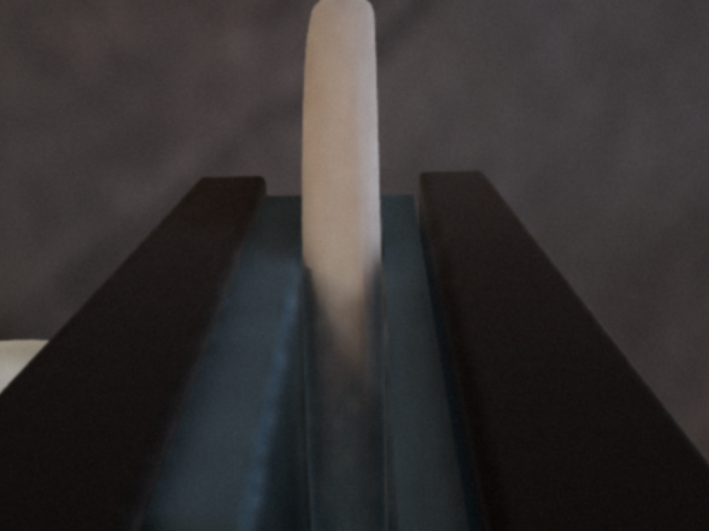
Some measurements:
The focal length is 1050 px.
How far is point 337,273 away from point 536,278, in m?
0.011 m
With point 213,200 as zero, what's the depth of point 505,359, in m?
-0.022 m
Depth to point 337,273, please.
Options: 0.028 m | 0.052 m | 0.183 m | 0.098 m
0.052 m
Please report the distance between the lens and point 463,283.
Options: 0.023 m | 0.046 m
0.046 m
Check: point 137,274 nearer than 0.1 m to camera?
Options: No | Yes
Yes
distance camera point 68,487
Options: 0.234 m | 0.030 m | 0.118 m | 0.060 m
0.030 m
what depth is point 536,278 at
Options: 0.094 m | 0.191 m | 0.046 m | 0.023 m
0.046 m
